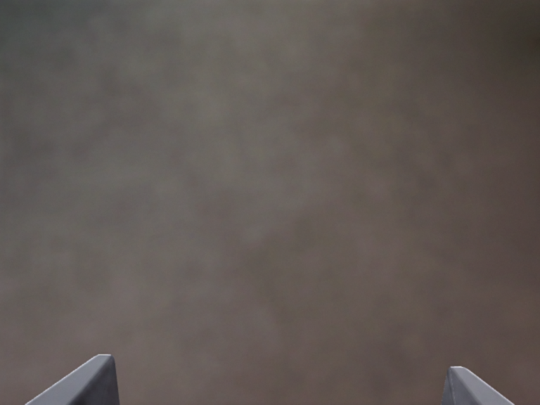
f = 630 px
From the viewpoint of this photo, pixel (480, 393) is 9.6 cm away.
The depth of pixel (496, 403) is 9.2 cm.
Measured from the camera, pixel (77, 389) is 9.3 cm away.
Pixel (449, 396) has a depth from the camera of 10.8 cm.
